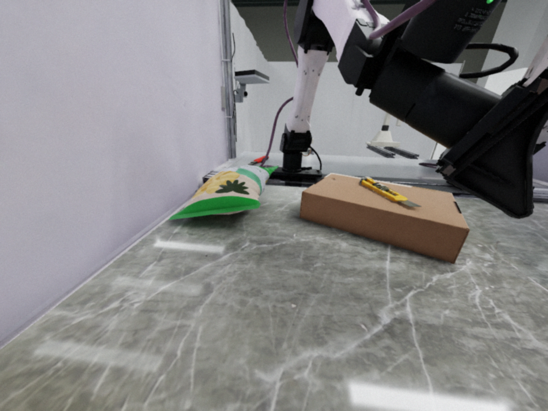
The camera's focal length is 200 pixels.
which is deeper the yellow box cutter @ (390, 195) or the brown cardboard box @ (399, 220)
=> The yellow box cutter.
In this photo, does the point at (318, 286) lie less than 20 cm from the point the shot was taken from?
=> No.
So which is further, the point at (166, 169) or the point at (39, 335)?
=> The point at (166, 169).
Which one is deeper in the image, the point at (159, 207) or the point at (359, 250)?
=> The point at (159, 207).
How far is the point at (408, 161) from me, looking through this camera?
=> Roughly 102.5 cm.
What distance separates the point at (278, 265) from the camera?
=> Roughly 30.3 cm.
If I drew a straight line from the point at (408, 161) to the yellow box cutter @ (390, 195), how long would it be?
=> Roughly 81.0 cm.
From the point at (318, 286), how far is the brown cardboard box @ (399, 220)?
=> Roughly 18.2 cm.
